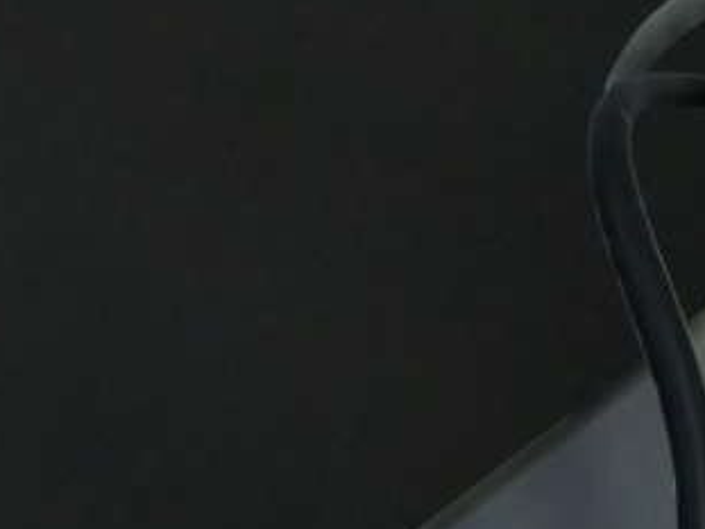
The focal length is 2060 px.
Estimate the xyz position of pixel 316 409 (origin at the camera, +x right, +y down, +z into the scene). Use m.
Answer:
(-0.019, 0.078, 1.109)

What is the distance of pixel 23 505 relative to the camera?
1106mm

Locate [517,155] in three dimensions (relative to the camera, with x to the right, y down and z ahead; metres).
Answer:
(0.091, -0.060, 1.153)

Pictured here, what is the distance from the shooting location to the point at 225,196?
116.4 centimetres

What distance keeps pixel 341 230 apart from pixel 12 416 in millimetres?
209

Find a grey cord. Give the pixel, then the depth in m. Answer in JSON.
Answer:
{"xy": [658, 37], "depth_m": 0.324}

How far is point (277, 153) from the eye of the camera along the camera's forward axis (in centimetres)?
117.1

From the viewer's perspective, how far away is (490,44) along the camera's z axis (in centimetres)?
118.1

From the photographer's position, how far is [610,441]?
0.996 feet

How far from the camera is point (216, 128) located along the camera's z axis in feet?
3.875

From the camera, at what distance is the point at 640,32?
0.331 meters

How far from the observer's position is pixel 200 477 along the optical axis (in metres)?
1.101

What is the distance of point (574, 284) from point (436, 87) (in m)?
0.143
